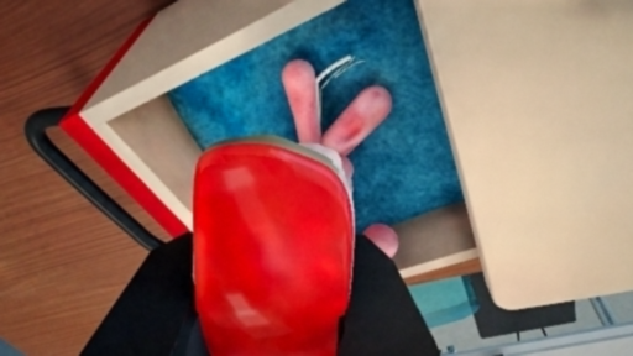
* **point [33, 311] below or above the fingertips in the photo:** Below.
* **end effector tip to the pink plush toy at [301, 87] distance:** 71 millimeters.
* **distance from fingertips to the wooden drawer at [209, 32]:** 71 millimeters.
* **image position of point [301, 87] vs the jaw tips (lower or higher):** Higher.
